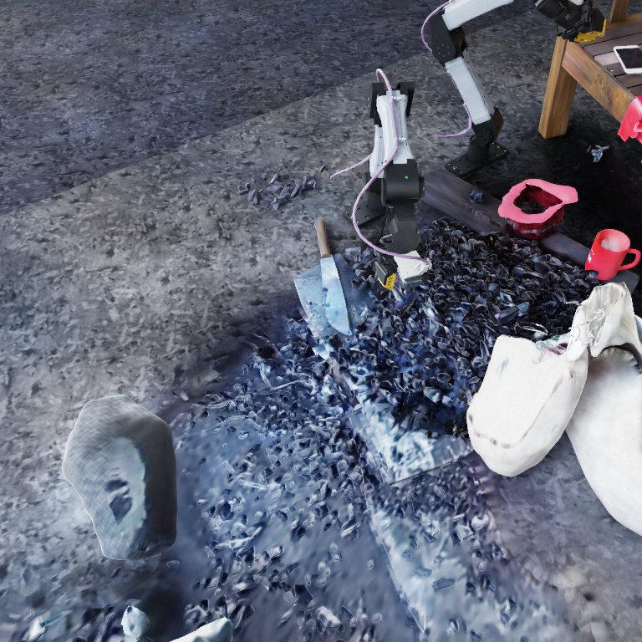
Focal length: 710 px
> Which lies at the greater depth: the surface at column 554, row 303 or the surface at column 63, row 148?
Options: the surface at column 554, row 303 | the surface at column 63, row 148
the surface at column 63, row 148
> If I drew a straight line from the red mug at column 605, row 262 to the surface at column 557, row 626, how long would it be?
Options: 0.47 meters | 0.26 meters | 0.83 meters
0.83 meters
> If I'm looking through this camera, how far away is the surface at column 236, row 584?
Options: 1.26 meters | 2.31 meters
1.26 meters
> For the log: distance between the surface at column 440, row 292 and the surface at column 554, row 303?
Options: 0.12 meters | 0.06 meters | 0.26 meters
0.26 meters
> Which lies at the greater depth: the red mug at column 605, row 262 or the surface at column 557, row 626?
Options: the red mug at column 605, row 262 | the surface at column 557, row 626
the red mug at column 605, row 262
